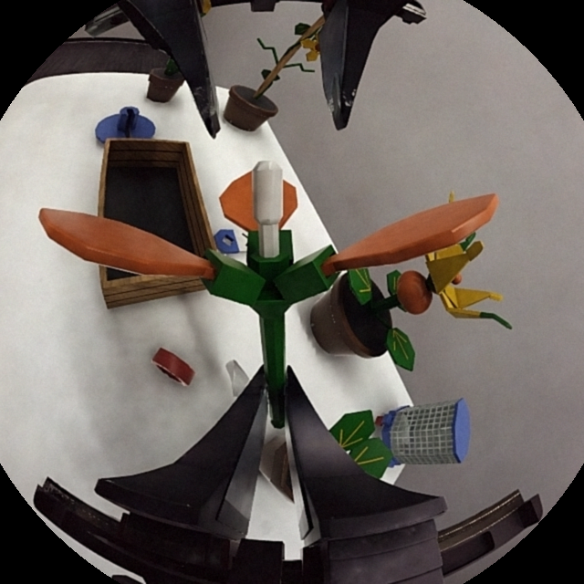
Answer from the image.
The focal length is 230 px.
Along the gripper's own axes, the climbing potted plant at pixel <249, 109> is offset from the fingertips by fifty-two millimetres left, two hundred one millimetres up and two hundred sixty-four millimetres forward.
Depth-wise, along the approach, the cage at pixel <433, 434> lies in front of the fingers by twelve millimetres.
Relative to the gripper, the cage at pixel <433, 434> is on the right.
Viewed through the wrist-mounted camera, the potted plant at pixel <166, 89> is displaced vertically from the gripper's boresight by two hundred forty millimetres up.
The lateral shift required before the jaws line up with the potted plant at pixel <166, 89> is one hundred sixty-two millimetres left.
